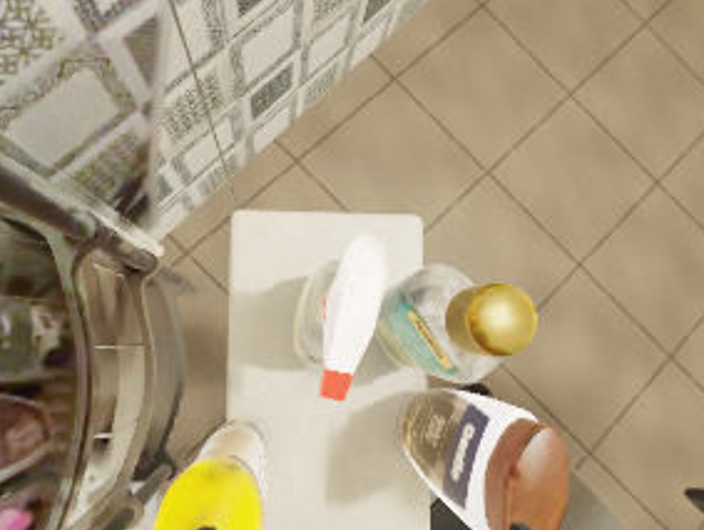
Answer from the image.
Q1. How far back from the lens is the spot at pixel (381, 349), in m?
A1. 0.470 meters

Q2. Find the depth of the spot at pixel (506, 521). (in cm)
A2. 25.0 centimeters

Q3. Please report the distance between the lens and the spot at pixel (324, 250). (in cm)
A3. 47.7 centimeters

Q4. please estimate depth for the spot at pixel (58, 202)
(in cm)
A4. 36.6 centimeters

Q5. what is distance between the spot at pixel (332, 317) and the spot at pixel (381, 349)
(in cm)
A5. 22.4 centimeters

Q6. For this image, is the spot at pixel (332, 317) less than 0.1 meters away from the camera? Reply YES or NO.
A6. NO

